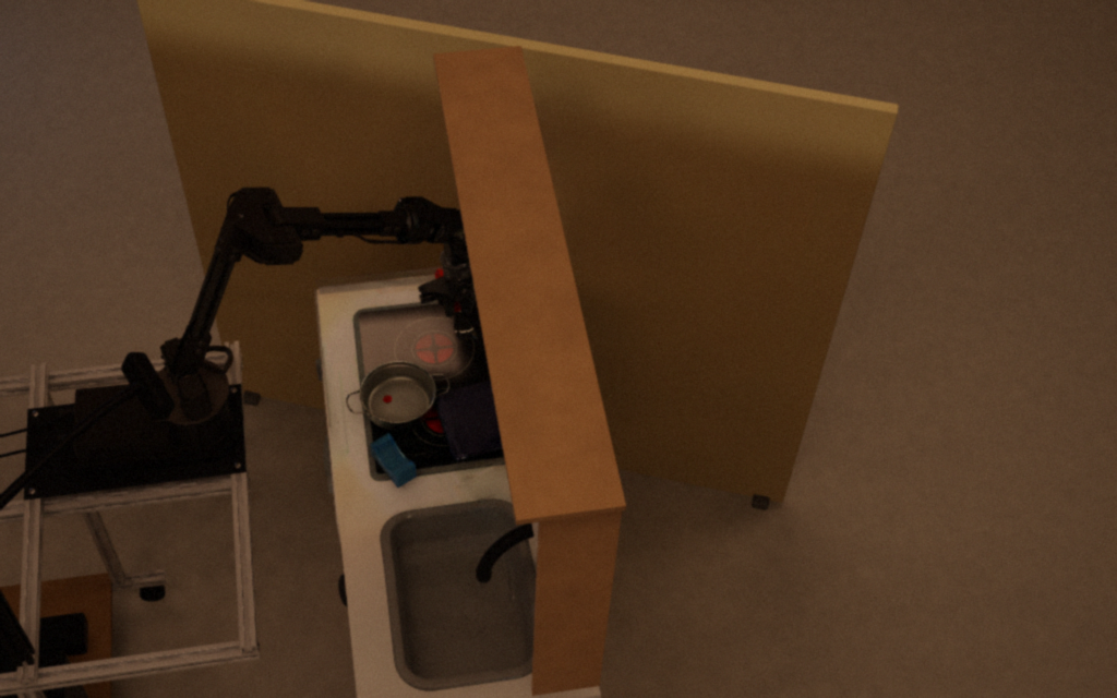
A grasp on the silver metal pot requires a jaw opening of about 0.10 meters.
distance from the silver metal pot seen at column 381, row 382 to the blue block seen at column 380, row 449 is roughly 0.12 meters
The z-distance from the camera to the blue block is 1.92 meters.
